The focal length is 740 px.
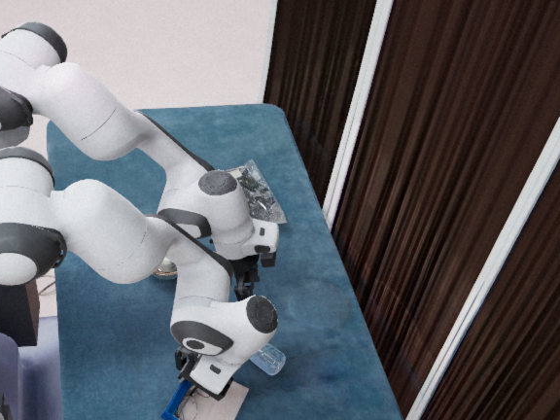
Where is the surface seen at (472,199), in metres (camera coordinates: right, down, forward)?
(0.395, -0.021, 1.517)

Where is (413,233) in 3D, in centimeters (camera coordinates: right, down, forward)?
(31.3, 5.6, 172.9)

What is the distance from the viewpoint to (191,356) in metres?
1.436

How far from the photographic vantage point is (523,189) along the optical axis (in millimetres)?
1378

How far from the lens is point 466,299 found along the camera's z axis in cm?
163.8

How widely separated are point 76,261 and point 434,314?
0.871 metres

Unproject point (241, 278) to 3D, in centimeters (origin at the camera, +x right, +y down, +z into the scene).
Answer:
(-7.9, 14.1, 151.6)

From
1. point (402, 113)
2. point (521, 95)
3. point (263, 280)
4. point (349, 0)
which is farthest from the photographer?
point (349, 0)

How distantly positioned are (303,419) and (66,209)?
2.596 ft

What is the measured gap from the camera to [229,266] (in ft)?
4.401

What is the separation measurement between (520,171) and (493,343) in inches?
14.40

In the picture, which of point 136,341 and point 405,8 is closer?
point 405,8

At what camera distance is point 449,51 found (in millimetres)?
1444

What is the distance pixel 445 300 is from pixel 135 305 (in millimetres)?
719

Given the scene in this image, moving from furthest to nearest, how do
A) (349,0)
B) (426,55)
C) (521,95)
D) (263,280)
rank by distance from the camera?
(349,0)
(263,280)
(426,55)
(521,95)

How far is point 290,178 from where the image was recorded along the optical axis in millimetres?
2091

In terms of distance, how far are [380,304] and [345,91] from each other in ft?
2.490

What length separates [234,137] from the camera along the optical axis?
218.3 centimetres

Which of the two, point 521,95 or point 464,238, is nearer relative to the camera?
point 521,95

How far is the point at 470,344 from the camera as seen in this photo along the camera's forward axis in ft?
5.329

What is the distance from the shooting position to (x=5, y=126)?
124.0 centimetres

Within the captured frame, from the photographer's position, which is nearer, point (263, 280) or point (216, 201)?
point (216, 201)

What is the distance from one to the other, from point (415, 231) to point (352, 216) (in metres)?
0.256
